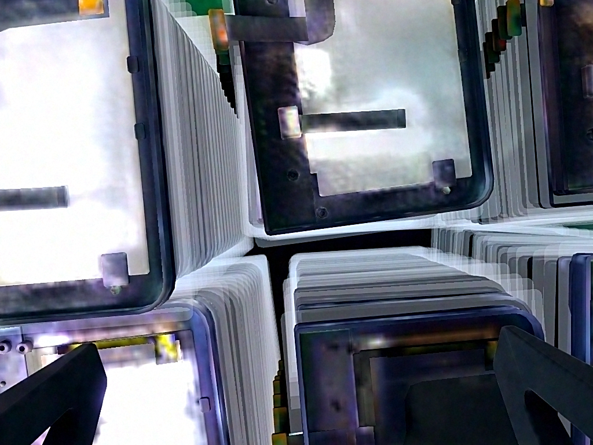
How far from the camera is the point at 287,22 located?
16.4 centimetres

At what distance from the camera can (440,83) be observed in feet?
0.551

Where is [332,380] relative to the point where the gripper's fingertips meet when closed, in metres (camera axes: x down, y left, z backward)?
(0.025, -0.013, -0.050)

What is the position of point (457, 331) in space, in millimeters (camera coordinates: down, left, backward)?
(41, -60, -161)

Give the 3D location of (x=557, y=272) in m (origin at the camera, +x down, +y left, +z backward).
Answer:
(0.020, -0.104, -0.171)

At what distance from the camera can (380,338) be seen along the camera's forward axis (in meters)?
0.161

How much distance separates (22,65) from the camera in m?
0.142

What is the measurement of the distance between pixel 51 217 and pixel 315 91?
0.104 metres

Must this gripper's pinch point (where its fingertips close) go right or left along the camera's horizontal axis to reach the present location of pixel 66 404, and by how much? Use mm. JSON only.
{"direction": "left", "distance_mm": 50}

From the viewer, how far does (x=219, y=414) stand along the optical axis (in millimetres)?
157

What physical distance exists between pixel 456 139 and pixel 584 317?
0.264ft

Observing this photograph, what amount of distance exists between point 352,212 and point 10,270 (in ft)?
0.400

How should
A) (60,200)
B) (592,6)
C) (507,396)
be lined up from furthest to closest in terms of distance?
(592,6) > (60,200) > (507,396)

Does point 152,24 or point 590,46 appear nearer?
point 152,24

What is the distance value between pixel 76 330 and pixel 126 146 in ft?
0.237

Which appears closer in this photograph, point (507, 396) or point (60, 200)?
point (507, 396)

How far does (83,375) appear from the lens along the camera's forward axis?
3.94 inches

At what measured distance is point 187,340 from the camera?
159mm

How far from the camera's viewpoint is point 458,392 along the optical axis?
16.0cm

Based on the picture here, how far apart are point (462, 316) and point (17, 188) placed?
160 mm

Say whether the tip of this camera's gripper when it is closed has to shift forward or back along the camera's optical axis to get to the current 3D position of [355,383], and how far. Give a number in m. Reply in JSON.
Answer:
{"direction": "forward", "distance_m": 0.051}

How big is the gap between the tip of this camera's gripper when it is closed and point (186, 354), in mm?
67

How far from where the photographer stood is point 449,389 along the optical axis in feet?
0.526

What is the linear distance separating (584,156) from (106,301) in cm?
18.3

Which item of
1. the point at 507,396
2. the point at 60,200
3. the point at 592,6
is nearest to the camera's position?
the point at 507,396

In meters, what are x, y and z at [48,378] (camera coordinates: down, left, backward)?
(0.031, 0.050, -0.087)

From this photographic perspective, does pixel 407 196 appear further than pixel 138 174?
Yes
